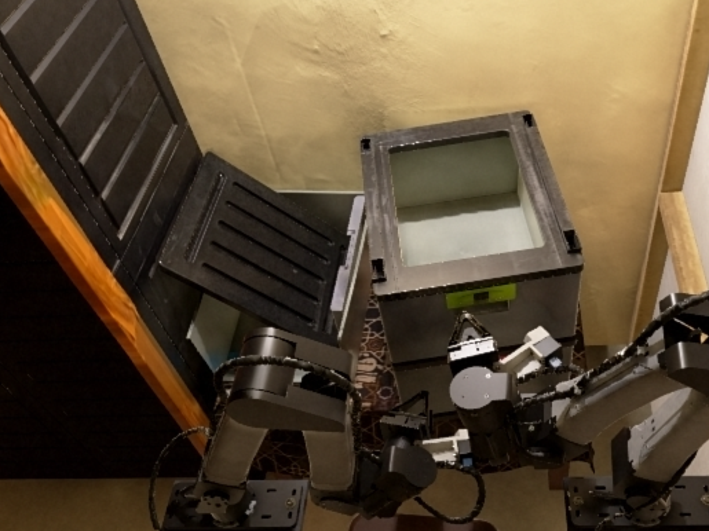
Prompt: Looking from the camera, how much further away is the point at 299,171 than the point at 631,98? Reply in plain English.
Response: The distance from the camera to the point at 299,171 minus the distance to the point at 631,98 comes out to 0.23m.

Prompt: I wonder if the point at 482,259 is further away from the camera than the point at 94,365. True or false?
Response: False

Prompt: Camera distance of the point at 242,191? Reply in plain English.
Response: The point at 242,191 is at a depth of 1.42m.

